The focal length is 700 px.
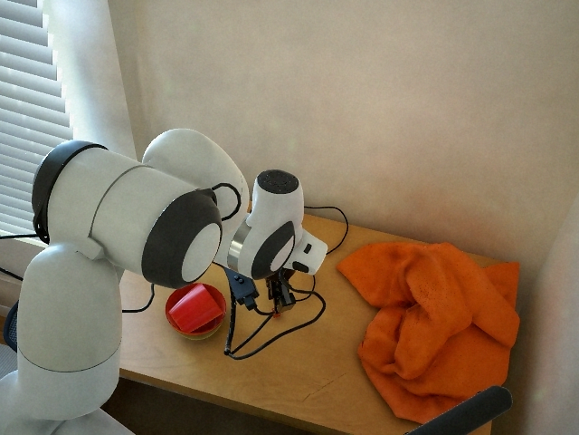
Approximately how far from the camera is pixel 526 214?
4.789ft

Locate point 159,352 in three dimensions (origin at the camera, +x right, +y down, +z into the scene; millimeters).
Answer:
(-252, 261, 1361)

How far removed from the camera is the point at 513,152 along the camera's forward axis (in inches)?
53.38

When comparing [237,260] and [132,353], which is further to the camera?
[132,353]

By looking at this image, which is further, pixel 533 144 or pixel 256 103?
pixel 256 103

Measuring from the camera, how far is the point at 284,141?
4.986 ft

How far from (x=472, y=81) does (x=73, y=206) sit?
0.81 m

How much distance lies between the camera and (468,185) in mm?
1451

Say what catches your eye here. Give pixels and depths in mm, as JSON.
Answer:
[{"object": "orange blanket", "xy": [431, 366], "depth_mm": 1271}, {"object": "red cup", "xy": [190, 313], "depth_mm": 1335}]

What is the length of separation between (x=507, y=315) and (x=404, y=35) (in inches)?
22.51

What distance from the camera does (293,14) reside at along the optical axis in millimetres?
1283

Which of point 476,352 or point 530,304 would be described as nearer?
point 476,352

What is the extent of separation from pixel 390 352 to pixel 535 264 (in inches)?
17.67

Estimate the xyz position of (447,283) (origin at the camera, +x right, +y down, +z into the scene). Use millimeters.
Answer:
(299, 124, 1321)

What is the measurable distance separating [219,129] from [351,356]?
574 mm

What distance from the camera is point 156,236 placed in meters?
0.69

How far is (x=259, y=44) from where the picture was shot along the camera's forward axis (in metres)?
1.35

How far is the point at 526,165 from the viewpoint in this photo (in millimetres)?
1369
